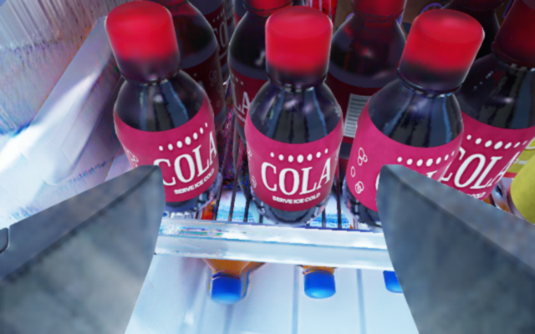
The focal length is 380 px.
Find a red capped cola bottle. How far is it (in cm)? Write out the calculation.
Position in the image: (297, 185)
Edge pixels: (246, 115), (342, 115)
Size in the image = 342 − 246 = 96 px
Actual size ≈ 4.7 cm
Distance = focal length × actual size ÷ size in the image = 380 × 4.7 ÷ 96 = 18.6 cm
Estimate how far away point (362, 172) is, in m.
0.200
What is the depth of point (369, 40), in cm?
20.1
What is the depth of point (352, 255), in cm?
22.7
